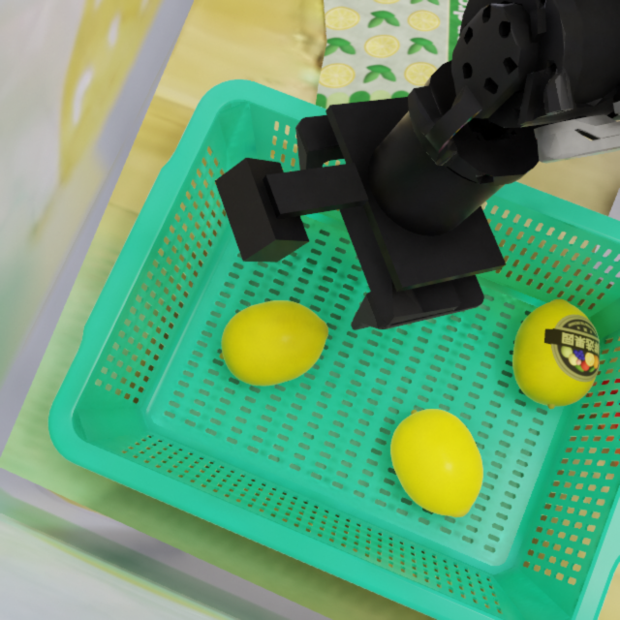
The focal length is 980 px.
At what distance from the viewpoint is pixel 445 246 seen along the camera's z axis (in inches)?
19.25

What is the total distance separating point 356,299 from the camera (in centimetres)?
70.8

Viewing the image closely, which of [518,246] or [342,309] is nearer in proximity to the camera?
[518,246]

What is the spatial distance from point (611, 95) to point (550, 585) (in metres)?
0.335

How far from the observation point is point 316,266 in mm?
713

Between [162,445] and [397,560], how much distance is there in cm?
17.5

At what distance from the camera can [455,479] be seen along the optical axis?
627 mm

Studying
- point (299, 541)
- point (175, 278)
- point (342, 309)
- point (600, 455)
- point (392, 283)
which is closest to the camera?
point (392, 283)

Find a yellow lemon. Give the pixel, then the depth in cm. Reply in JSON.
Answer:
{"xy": [298, 339], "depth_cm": 64.9}

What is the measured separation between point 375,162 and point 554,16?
5.49 inches

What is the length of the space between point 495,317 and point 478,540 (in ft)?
0.516

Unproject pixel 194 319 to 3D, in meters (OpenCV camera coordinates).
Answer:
(-0.083, 0.007, 0.706)

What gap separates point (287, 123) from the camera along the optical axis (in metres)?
0.638

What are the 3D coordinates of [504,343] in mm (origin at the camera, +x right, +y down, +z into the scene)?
(139, 24, 700)

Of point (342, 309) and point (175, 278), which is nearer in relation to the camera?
point (175, 278)

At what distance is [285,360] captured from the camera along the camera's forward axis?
65.0cm

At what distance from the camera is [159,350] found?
2.233 ft

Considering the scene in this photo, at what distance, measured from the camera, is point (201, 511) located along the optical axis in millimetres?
578

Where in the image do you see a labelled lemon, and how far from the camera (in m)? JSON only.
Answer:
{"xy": [556, 360], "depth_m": 0.639}
